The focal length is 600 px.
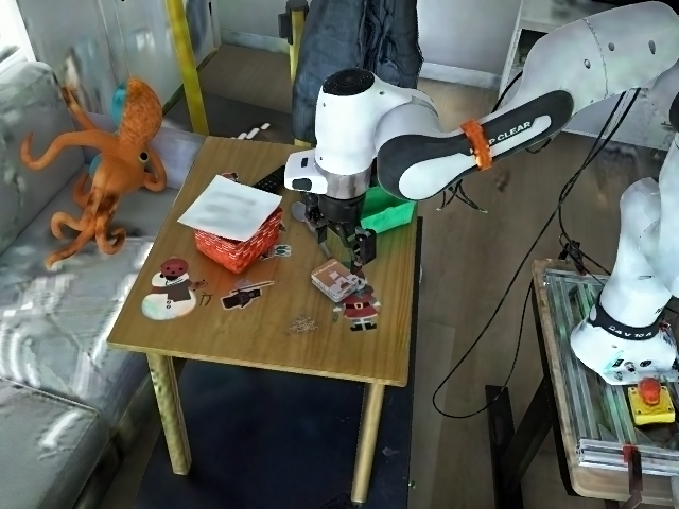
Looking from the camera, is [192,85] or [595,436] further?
[192,85]

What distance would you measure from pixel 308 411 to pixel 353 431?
0.125 meters

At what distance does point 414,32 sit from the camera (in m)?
1.636

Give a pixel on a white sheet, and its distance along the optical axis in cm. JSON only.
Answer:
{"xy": [230, 202], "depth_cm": 112.8}

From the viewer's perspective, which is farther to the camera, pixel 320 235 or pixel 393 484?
pixel 393 484

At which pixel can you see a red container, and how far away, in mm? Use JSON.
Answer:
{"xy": [241, 252], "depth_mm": 1084}

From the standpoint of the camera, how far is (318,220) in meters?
1.014

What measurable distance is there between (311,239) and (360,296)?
0.173 metres

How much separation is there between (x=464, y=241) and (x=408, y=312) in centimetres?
155.7

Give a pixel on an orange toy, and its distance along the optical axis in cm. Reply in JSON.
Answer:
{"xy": [117, 165], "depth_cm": 185.3}

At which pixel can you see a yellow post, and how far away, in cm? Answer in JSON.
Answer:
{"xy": [187, 80], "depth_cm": 246.2}

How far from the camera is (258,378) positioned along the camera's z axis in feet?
5.213

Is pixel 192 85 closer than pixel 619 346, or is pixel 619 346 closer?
pixel 619 346

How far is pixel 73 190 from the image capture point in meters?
2.035

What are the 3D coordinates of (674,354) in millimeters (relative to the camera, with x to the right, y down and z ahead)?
(677, 203, 1220)

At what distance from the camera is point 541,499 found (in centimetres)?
180.2

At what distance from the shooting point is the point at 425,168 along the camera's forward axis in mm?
765

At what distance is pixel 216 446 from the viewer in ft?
4.758

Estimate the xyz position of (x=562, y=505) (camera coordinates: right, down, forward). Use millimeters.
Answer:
(664, 746, 1794)

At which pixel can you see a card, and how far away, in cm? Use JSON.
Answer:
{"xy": [333, 277], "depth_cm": 109.5}

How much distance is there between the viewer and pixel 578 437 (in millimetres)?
1174

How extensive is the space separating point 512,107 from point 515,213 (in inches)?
80.18
